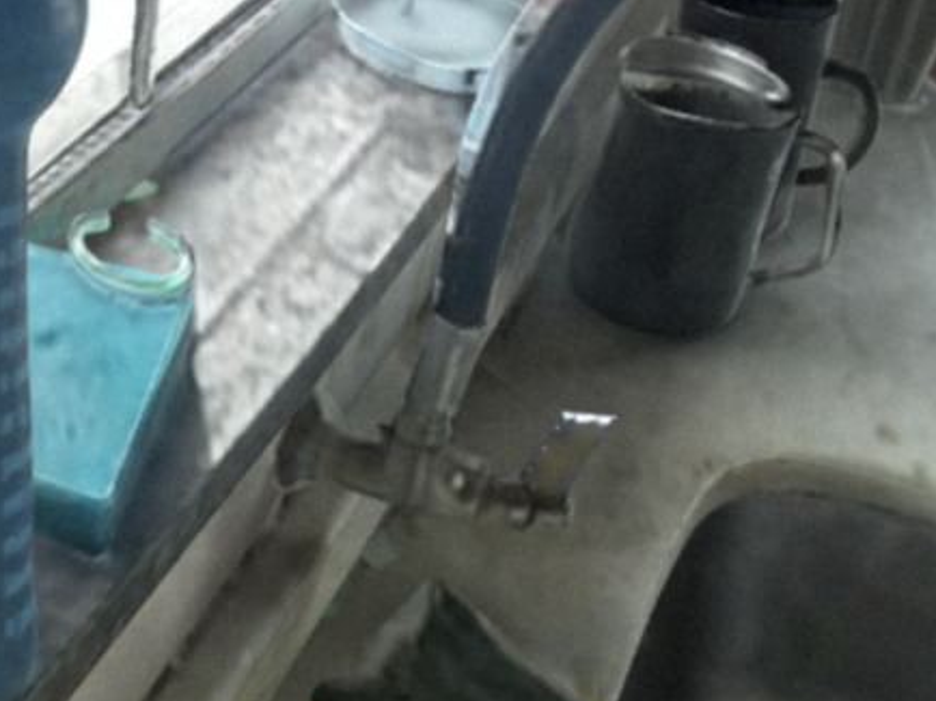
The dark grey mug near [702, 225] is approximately 120 mm in width.
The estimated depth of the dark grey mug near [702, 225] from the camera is 966 mm.
